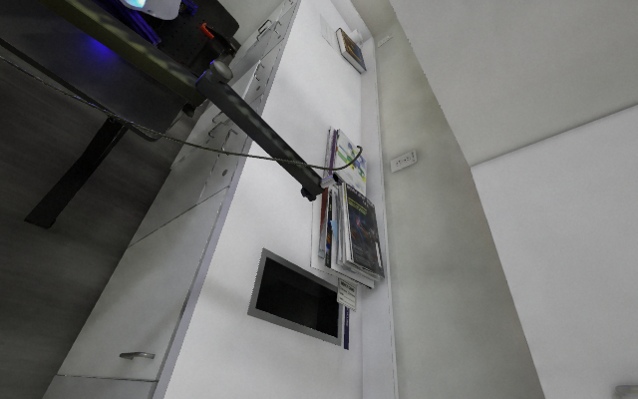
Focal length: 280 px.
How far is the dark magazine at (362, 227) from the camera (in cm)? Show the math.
Real size ≈ 27.6 cm
Edges: (357, 190), (368, 270)
Size in the image = sqrt((368 - 357)^2 + (270 - 190)^2) = 81 px
Distance from the camera = focal length * real size / size in the image = 280 * 27.6 / 81 = 95.4 cm
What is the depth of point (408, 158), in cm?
121.1
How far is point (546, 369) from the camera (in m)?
0.374
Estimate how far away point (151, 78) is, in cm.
61.1
